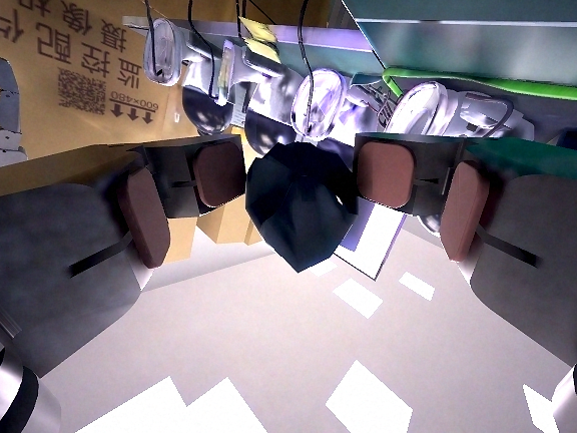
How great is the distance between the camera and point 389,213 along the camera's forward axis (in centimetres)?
58.8

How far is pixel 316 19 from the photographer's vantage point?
0.57 metres

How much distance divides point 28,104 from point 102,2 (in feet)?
1.10

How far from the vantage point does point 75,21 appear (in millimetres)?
644

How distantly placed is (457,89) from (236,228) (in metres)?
1.83

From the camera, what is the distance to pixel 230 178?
0.405 ft

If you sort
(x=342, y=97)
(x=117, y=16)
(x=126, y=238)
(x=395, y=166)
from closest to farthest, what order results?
(x=126, y=238)
(x=395, y=166)
(x=342, y=97)
(x=117, y=16)

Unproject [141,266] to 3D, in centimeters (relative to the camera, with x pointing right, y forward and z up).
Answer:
(-4.1, 6.9, -1.4)

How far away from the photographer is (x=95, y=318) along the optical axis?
2.26 inches

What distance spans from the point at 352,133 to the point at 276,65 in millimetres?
166

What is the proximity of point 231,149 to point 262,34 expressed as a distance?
0.766 feet

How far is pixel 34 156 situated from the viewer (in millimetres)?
714

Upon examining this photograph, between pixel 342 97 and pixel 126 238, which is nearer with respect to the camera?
pixel 126 238

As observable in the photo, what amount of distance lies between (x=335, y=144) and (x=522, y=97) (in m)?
0.23

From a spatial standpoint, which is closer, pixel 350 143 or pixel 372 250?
pixel 350 143

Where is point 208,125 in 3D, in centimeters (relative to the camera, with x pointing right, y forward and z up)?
(-15.9, 48.7, 18.8)

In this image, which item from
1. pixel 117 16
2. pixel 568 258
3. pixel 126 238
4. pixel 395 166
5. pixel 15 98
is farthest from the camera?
pixel 117 16

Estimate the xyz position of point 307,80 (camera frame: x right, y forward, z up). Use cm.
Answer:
(3.3, 34.5, 20.8)

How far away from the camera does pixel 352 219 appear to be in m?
0.12

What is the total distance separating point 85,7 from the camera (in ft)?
2.11

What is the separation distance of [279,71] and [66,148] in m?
0.75

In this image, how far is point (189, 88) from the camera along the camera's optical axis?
0.45 meters

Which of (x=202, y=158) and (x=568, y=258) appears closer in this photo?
(x=568, y=258)
